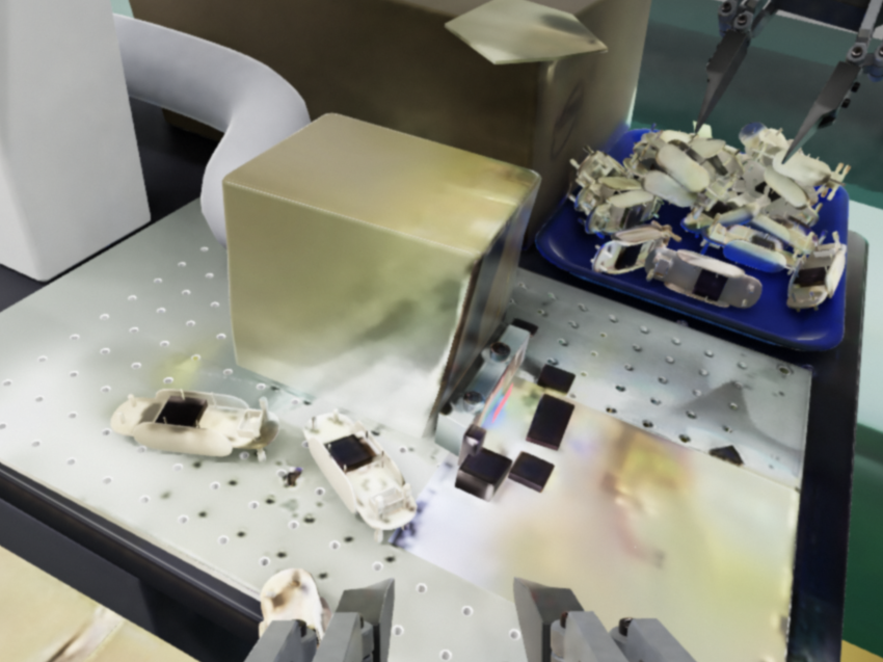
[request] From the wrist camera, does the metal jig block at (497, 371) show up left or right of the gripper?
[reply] right
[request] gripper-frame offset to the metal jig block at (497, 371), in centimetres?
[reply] Measured from the fingertips in gripper coordinates, the metal jig block at (497, 371) lies 3.2 centimeters to the right, 7.0 centimeters up and 19.8 centimeters forward.
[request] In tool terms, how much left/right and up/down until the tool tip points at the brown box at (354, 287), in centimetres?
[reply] Jog 4.8 centimeters to the left and 11.4 centimeters up.
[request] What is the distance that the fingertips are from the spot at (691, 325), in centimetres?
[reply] It measures 39.0 centimeters.
